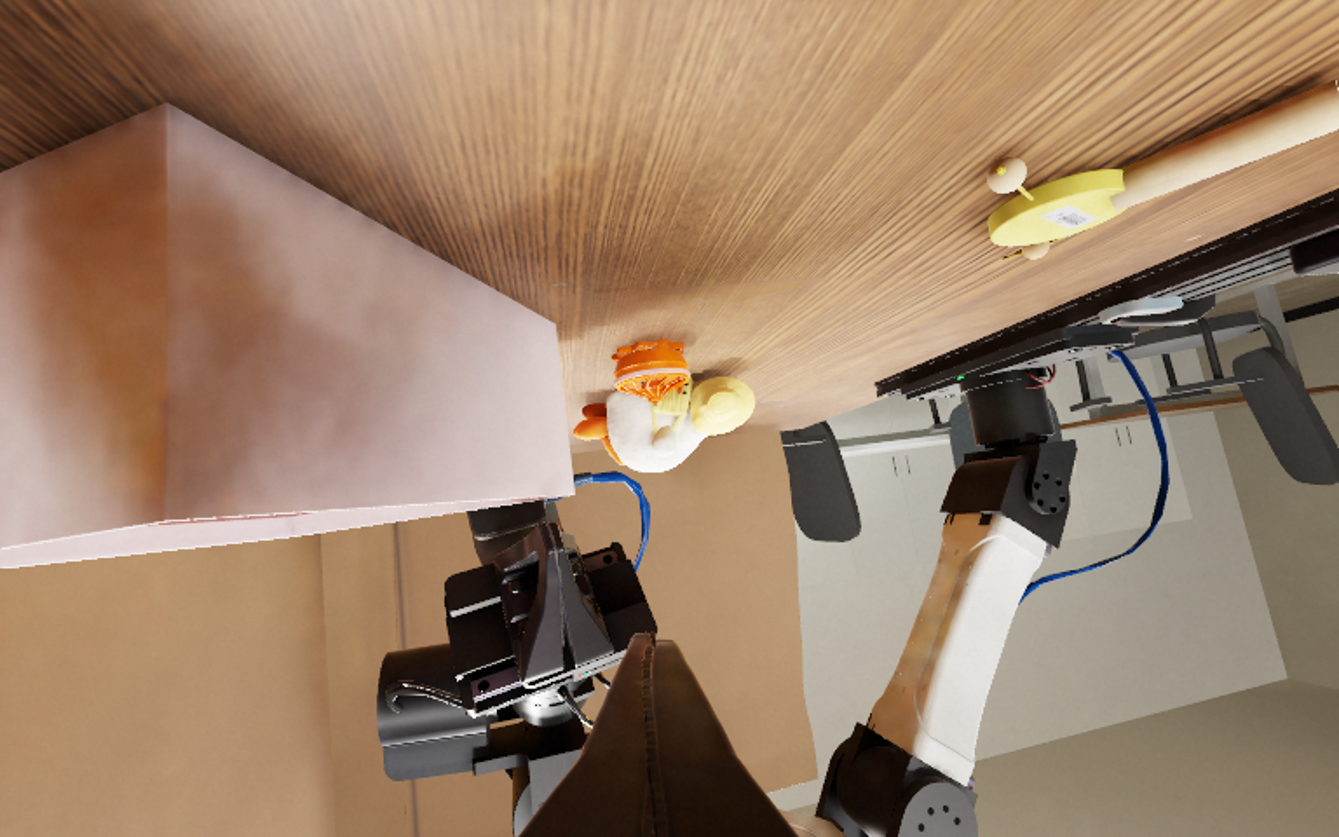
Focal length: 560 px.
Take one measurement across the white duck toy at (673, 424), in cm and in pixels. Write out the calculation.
Actual span ≈ 14.8 cm
Opposite edges: (592, 439), (753, 410)
Apparent span = sqrt((753 - 592)^2 + (439 - 410)^2) = 164 px
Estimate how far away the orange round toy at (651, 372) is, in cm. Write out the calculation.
Actual span ≈ 4.6 cm
Opposite edges: (615, 377), (686, 369)
Apparent span = sqrt((686 - 615)^2 + (377 - 369)^2) = 71 px
Depth = focal length * actual span / apparent span = 560 * 4.6 / 71 = 36.3 cm
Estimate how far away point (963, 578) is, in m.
0.445
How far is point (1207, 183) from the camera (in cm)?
24.1
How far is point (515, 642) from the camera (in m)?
0.267
